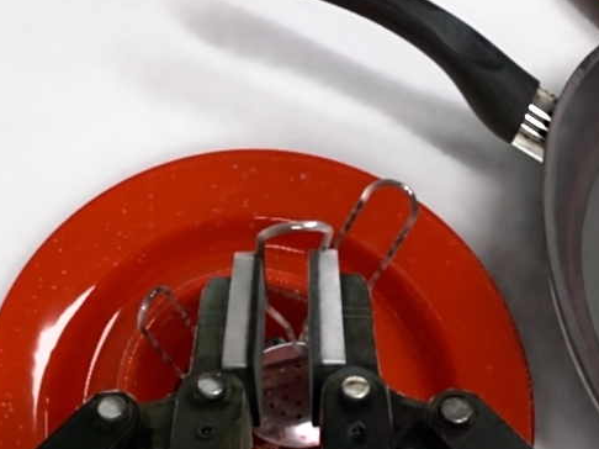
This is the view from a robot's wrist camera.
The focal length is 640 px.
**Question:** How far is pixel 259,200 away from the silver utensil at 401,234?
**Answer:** approx. 0.144 meters

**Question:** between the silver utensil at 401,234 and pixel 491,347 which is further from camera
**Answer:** pixel 491,347

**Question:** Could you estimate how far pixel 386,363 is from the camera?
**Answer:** approx. 0.299 meters

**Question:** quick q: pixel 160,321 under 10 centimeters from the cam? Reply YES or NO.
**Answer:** NO

